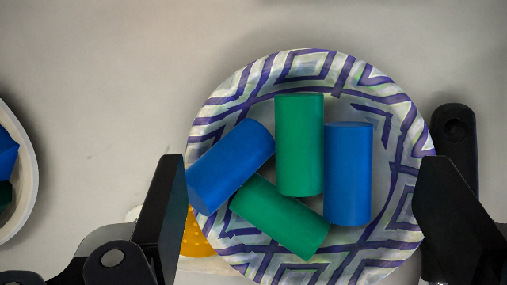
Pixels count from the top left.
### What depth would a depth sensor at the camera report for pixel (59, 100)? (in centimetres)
27.9

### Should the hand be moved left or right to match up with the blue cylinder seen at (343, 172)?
right

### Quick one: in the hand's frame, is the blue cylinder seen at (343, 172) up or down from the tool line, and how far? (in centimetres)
down 5.7

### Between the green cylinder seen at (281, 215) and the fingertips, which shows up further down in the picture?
the green cylinder seen at (281, 215)

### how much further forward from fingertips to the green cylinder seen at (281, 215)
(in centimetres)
7.1

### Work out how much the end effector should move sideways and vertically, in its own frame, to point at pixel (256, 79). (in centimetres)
left 1.4, down 1.2

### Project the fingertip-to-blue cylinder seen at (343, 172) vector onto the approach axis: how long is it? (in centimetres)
7.6

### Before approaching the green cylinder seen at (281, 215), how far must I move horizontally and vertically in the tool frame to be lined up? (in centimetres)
right 0.2, down 8.6

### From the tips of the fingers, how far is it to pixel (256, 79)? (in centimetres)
10.7

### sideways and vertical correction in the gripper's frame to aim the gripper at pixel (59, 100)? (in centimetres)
left 15.5, down 4.5

